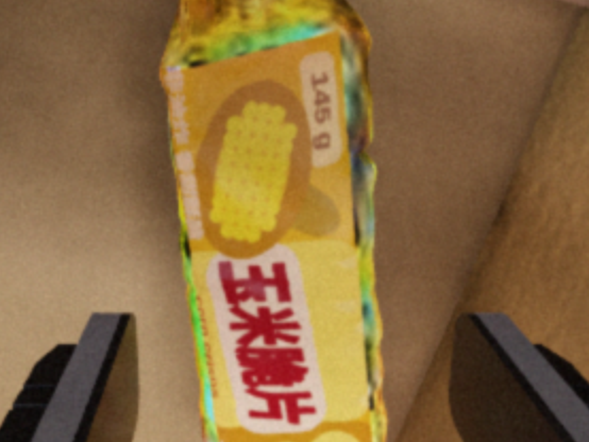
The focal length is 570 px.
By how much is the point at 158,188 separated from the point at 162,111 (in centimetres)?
3.0

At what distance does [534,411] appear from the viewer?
82mm

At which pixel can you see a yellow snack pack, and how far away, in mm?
(307, 134), 157 mm

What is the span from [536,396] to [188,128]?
0.106 metres

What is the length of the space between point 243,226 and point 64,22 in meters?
0.096

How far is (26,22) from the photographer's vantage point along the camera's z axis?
0.596 feet

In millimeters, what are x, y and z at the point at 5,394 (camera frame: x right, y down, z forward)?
(-123, 72, 242)

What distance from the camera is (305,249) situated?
0.563 feet

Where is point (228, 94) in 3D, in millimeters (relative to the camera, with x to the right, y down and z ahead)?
(-19, -35, 152)

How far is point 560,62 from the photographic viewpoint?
0.204 m

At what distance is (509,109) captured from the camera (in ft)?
0.686

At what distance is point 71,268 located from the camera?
8.70 inches

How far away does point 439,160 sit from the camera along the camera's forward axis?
0.215 m

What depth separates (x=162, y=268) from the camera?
22.4 centimetres

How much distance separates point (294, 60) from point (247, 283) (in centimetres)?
6.8
